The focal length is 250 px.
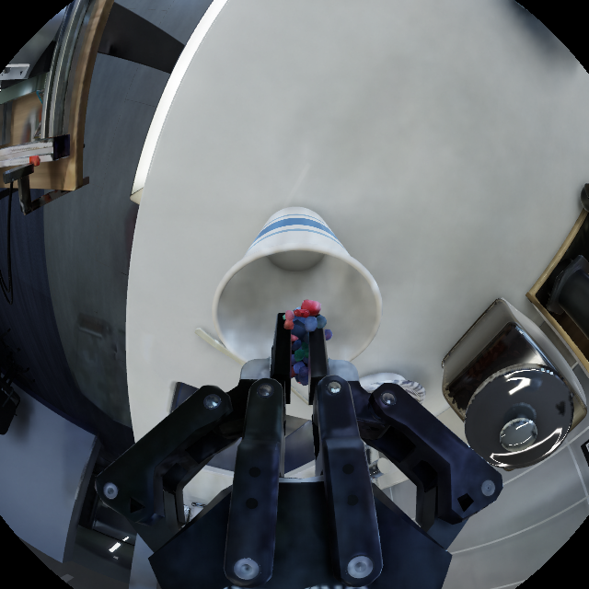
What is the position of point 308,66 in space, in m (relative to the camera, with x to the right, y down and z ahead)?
(0.011, -0.171, 0.136)

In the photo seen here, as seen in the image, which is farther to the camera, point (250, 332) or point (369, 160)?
point (369, 160)

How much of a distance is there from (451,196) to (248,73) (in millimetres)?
203

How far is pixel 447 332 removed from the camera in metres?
0.291

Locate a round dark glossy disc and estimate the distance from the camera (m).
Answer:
(518, 430), 0.145 m

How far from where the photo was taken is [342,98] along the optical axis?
0.495 ft

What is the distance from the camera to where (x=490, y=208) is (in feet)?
0.637

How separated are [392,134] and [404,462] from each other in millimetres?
215

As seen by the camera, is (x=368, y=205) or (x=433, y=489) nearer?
(x=433, y=489)

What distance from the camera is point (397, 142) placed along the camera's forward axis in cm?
16.9

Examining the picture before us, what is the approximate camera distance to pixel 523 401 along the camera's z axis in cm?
15.8

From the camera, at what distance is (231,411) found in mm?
77

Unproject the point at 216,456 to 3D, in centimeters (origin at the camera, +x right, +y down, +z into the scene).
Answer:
(-27.0, 56.3, 72.6)

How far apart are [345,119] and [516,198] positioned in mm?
202

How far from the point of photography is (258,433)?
0.219 feet

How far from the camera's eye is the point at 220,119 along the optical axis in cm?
16.0

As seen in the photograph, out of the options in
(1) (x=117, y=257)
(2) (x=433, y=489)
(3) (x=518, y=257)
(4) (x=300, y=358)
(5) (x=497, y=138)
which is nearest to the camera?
(2) (x=433, y=489)

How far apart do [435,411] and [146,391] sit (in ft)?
1.834
